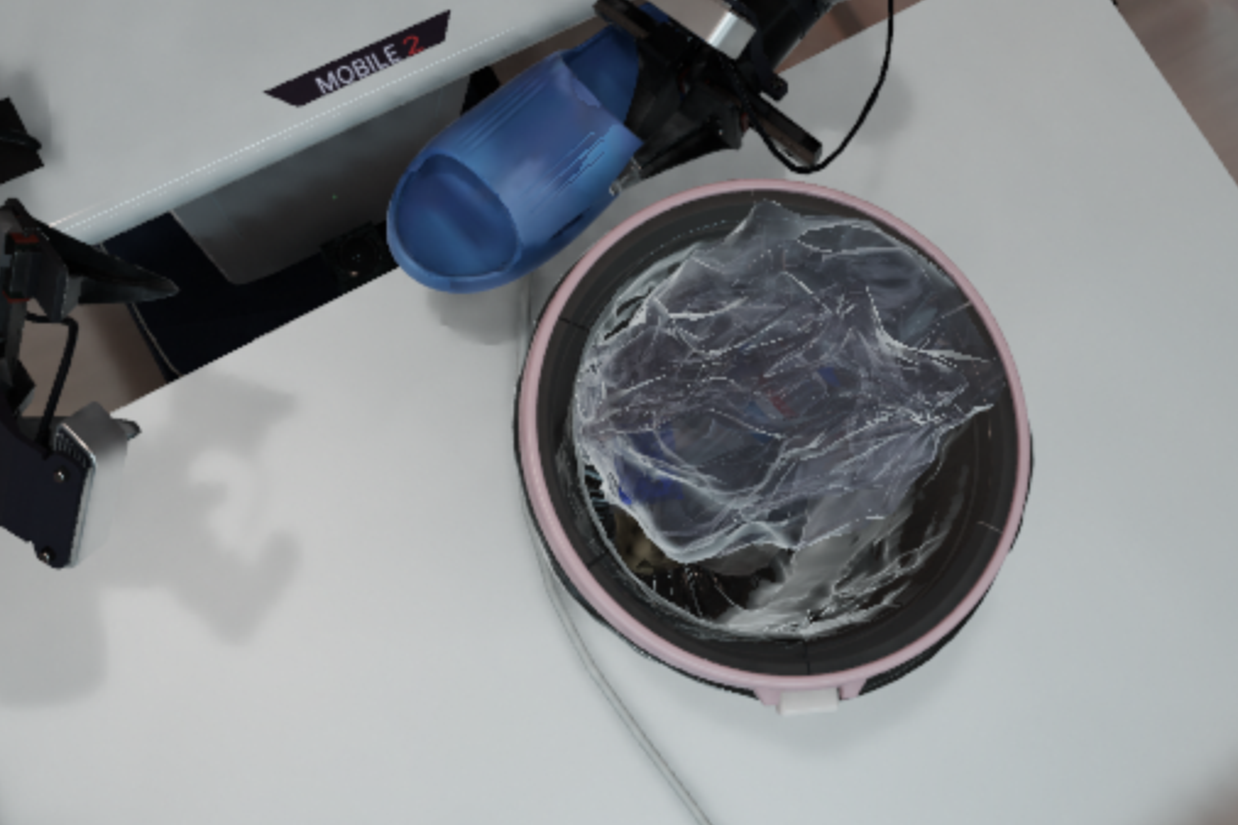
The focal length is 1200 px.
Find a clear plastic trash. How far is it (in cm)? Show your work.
Position in the image: (811, 336)
Opposite edges: (641, 523), (925, 259)
Apparent size = sqrt((925 - 641)**2 + (523 - 259)**2) = 388 px
Real size ~ 18.3 cm
Depth = focal length * real size / apparent size = 1200 * 18.3 / 388 = 56.6 cm
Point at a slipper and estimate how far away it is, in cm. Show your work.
Position in the image: (490, 182)
Opposite edges: (478, 103), (575, 237)
Apparent size = sqrt((575 - 478)**2 + (237 - 103)**2) = 165 px
Real size ~ 9.8 cm
Depth = focal length * real size / apparent size = 1200 * 9.8 / 165 = 71.3 cm
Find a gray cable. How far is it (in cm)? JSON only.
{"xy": [678, 789], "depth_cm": 78.7}
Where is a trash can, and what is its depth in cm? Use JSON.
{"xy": [786, 689], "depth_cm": 55.3}
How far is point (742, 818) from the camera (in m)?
0.796
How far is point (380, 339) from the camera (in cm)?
82.9
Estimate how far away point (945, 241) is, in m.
0.900
